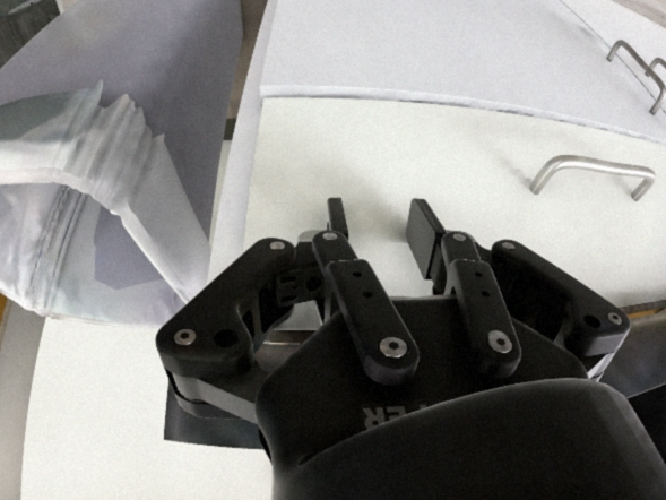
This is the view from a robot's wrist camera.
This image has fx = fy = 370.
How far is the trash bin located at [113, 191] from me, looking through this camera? 234 mm from the camera.
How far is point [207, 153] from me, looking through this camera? 519 mm from the camera.
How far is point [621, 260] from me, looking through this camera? 179 mm from the camera.
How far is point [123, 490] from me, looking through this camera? 561 mm from the camera.
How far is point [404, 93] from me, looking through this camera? 234 mm from the camera.
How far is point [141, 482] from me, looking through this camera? 577 mm from the camera.
